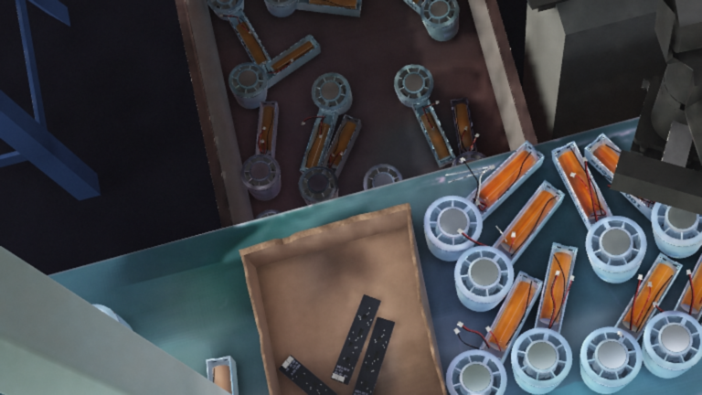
Operator: how far apart the handheld fan at pixel (327, 93) and the spot at (638, 313)
Options: 0.77 meters | 2.21 meters | 3.76 meters | 1.30 meters
Robot: 0.77 meters
Operator: what is distance of the handheld fan at pixel (327, 93) to the camera
Options: 1.92 meters | 1.14 meters
Robot: 1.92 meters
Operator: Does the spot at (638, 313) or the spot at (81, 252) sit farther from the camera?
Options: the spot at (81, 252) | the spot at (638, 313)
Robot: the spot at (81, 252)
Operator: Which is nearer in depth, the spot at (420, 63) or the spot at (595, 222)?
Options: the spot at (595, 222) | the spot at (420, 63)
Robot: the spot at (595, 222)
